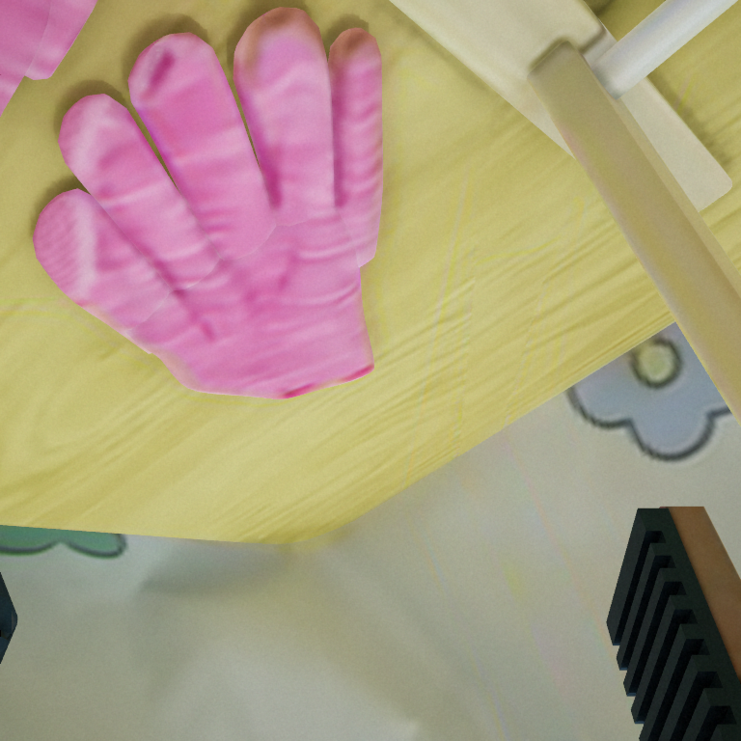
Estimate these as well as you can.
Input: Does the TCP fall short of the spot at (212, 105) after 30 cm along its heading? Reply YES or NO.
Output: NO.
Input: Where's the pink glove at (275, 301) relative to the claw, left or right? Tell me briefly.
Output: My answer: left.
Input: Which way is the spot at (212, 105), left or right of the gripper jaws? Tell me briefly.
Output: left
Input: Along the approach axis only, how far from the fingertips to the spot at (333, 365) in cm? Tell me briefly.
Output: 17.3 cm from the fingertips.
